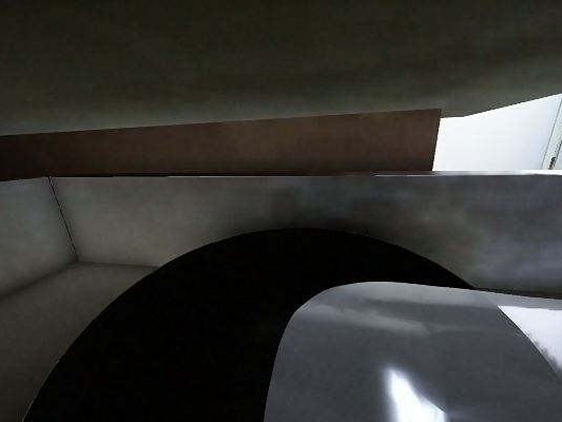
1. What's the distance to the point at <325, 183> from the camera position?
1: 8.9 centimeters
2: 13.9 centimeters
1
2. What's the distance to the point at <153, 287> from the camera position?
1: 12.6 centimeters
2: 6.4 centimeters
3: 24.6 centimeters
2
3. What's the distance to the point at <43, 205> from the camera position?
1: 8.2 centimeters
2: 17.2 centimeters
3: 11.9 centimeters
3
